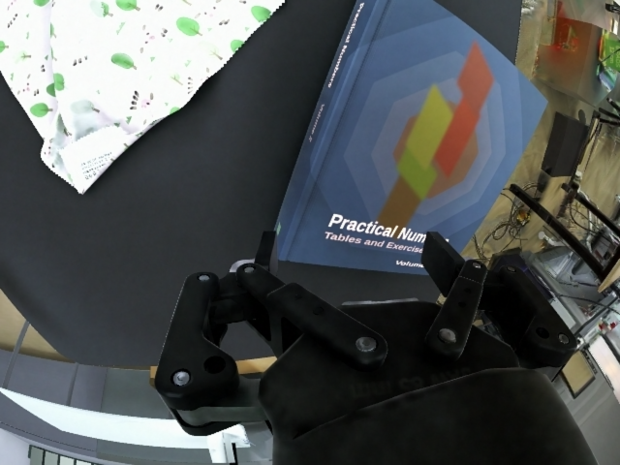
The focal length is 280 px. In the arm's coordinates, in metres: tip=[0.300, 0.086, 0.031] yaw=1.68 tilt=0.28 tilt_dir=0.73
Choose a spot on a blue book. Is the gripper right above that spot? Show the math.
Blue book: at (406, 149)
Where the gripper would land: (327, 192)
Gap right in the picture ≈ 0.061 m
Gap up in the picture ≈ 0.034 m
Picture right, in the arm's axes = (cos(yaw), sin(yaw)) = (cos(1.68), sin(1.68)) = (-0.109, 0.994)
Picture up, in the arm's axes = (-sin(yaw), cos(yaw)) = (-0.994, -0.109)
Move = gap right × picture right + gap up × picture up = 0.061 × (-0.109, 0.994) + 0.034 × (-0.994, -0.109) = (-0.040, 0.057) m
New position = tip + move = (0.300, 0.086) + (-0.040, 0.057) = (0.260, 0.143) m
Length of the move = √((-0.040)² + 0.057²) = 0.070 m
Lined up (within 0.02 m)? 0.070 ≥ 0.02, so no
